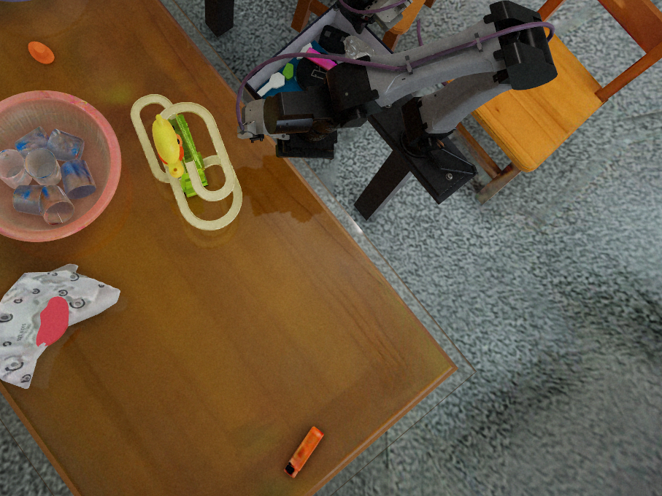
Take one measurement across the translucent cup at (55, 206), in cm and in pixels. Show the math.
Physical span: about 6.8 cm
Endpoints: (45, 186), (63, 222)
Span in the image = sqrt((63 - 45)^2 + (222 - 186)^2) = 40 px
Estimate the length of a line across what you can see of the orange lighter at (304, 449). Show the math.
Physical span: about 8.7 cm
Endpoints: (288, 474), (318, 429)
Span in the image = sqrt((318 - 288)^2 + (474 - 429)^2) = 54 px
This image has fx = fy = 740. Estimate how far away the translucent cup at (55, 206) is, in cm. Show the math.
Distance = focal length * physical span / span in the image = 740 * 6.8 / 40 = 125.8 cm
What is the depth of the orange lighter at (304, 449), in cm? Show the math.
Distance = focal length * physical span / span in the image = 740 * 8.7 / 54 = 119.2 cm
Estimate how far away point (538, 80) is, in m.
1.036
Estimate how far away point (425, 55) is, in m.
1.004
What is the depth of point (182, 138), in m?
1.244
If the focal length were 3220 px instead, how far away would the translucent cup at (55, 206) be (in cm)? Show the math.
Distance = focal length * physical span / span in the image = 3220 * 6.8 / 40 = 547.4 cm
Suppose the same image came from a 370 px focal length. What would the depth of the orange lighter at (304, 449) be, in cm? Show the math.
Distance = focal length * physical span / span in the image = 370 * 8.7 / 54 = 59.6 cm
